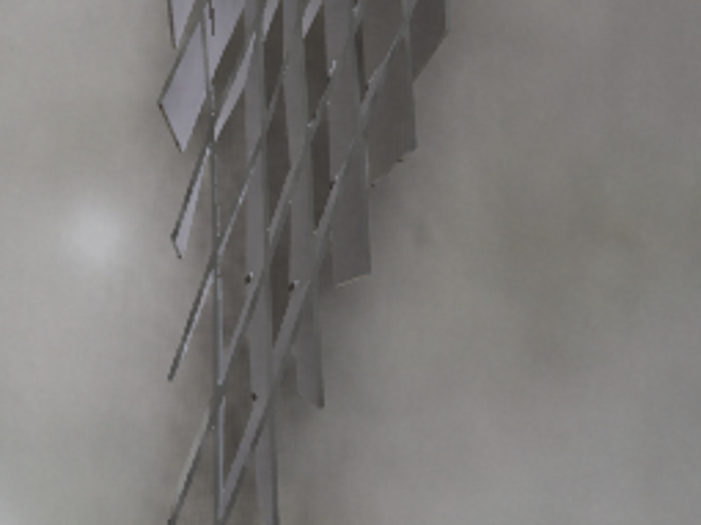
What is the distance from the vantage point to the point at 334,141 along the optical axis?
0.138 metres

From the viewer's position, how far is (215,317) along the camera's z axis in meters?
0.109

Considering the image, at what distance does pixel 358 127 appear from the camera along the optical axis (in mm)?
115

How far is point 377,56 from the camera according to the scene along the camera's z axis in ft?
0.444
